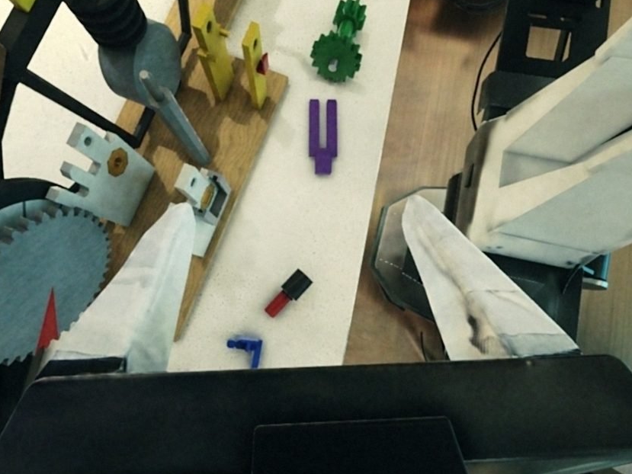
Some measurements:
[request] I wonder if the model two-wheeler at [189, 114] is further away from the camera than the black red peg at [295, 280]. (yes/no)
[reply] yes
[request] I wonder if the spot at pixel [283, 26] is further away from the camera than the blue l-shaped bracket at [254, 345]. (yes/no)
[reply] yes
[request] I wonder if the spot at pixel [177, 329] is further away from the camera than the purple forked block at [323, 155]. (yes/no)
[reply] no
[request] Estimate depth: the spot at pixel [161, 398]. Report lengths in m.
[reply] The camera is 0.046 metres from the spot at pixel [161, 398].
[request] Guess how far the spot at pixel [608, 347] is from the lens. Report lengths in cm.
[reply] 131.5 centimetres from the camera.
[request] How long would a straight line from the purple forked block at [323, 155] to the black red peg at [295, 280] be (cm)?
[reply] Around 17.2 centimetres.
